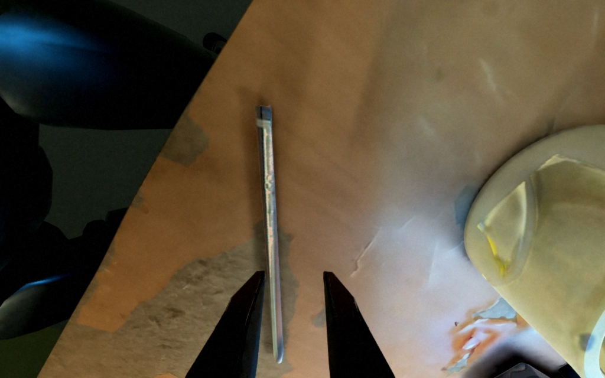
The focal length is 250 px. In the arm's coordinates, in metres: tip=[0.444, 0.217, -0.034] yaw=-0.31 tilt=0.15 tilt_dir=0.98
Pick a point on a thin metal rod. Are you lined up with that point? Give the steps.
Thin metal rod: pixel (263, 153)
Spot straight below the gripper: (293, 226)
Error right in the picture ≈ -0.013 m
Error up in the picture ≈ 0.044 m
Picture right, in the arm's axes = (cos(yaw), sin(yaw)) = (cos(-0.31), sin(-0.31)) = (0.952, -0.305)
Picture up, in the arm's axes = (-sin(yaw), cos(yaw)) = (0.305, 0.952)
Move = error right × picture right + error up × picture up = -0.013 × (0.952, -0.305) + 0.044 × (0.305, 0.952) = (0.001, 0.046) m
Goal = tip + move = (0.444, 0.217) + (0.001, 0.046) = (0.445, 0.263) m
Distance to move = √(0.001² + 0.046²) = 0.046 m
Lined up (within 0.02 m)? 0.046 ≥ 0.02, so no
